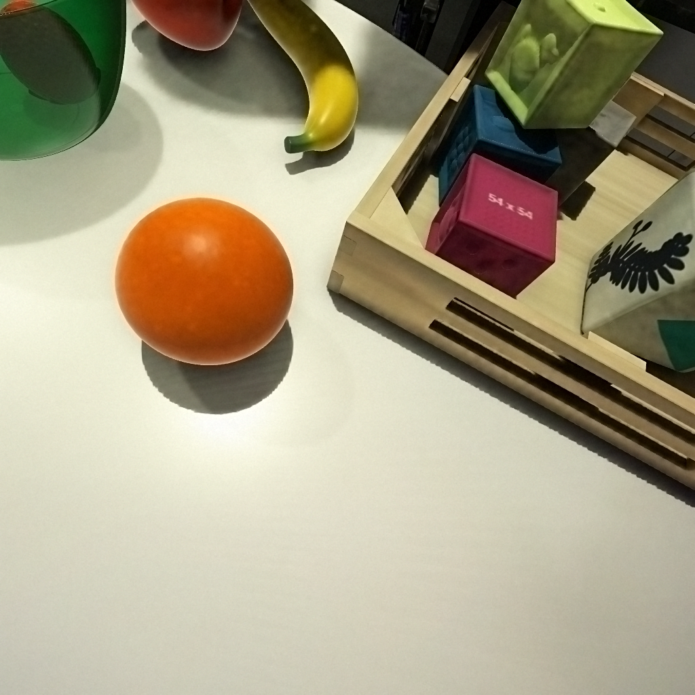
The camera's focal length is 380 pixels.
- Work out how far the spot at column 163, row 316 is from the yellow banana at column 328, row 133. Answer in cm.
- approx 18 cm
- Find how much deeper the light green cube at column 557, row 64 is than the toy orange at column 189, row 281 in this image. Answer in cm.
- The gap is 7 cm.
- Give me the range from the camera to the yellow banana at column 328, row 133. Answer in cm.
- That's 24 cm.
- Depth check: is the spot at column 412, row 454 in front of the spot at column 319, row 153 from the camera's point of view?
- yes
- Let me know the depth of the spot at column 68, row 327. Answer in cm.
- I'd say 18 cm.
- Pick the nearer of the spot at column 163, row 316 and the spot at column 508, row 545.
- The spot at column 163, row 316, by the look of it.
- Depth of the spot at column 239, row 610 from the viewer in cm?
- 15 cm.
